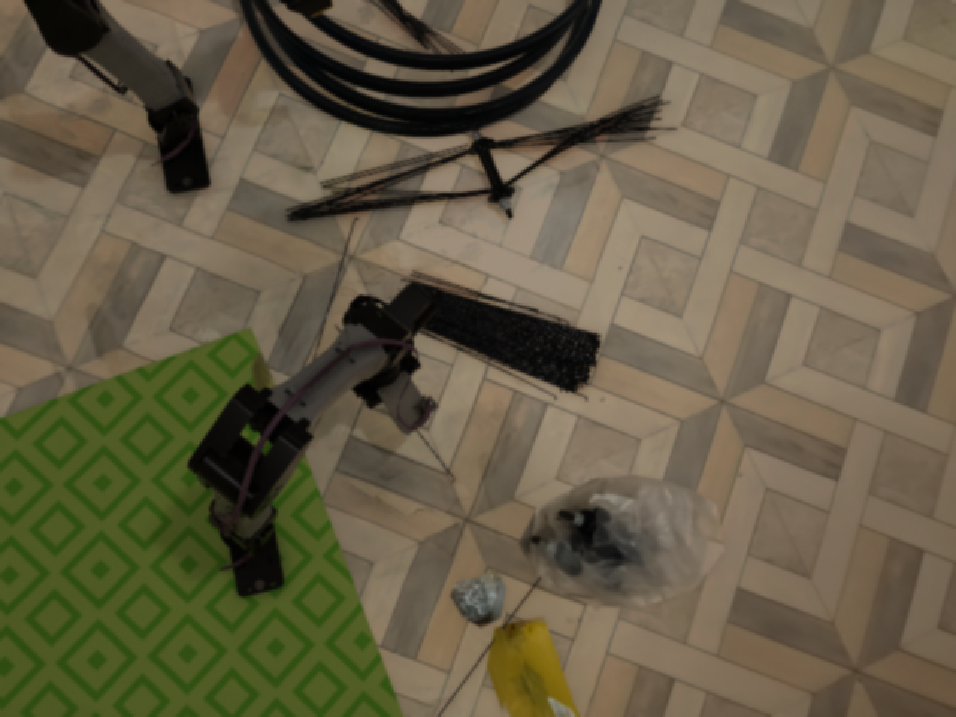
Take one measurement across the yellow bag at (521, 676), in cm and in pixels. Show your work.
Actual size ≈ 10.7 cm
Edges: (494, 686), (559, 664)
Size in pixels = √((559 − 494)² + (686 − 664)²) = 69 px
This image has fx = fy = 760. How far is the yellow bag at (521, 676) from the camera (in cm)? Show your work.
Depth = focal length × actual size ÷ size in pixels = 760 × 10.7 ÷ 69 = 117.9 cm
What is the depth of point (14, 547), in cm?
115.1
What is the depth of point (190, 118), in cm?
118.7
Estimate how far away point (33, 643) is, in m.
1.13
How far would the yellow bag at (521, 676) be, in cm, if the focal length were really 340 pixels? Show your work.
Depth = focal length × actual size ÷ size in pixels = 340 × 10.7 ÷ 69 = 52.7 cm
